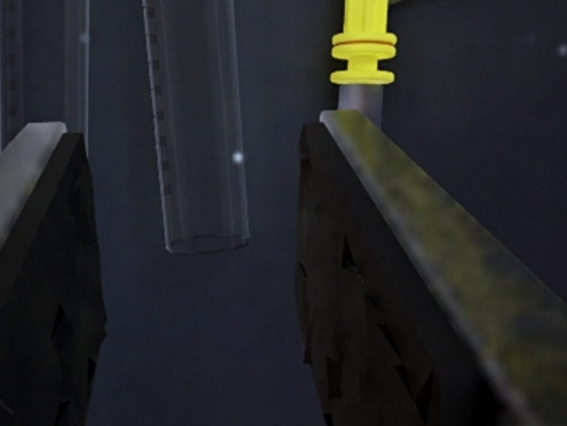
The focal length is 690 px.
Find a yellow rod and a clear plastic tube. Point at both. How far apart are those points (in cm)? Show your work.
Yellow rod: pixel (359, 45), depth ≈ 14.3 cm
Clear plastic tube: pixel (214, 175), depth ≈ 14.2 cm
Difference in the image plane ≈ 4.0 cm
Depth difference = 14.3 − 14.2 = 0.1 cm
Total distance = √(difference in the image plane² + depth difference²) = √(4.0² + 0.1²) = 4.0 cm
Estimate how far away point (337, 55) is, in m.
0.148
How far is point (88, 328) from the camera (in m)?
0.068
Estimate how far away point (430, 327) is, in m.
0.037
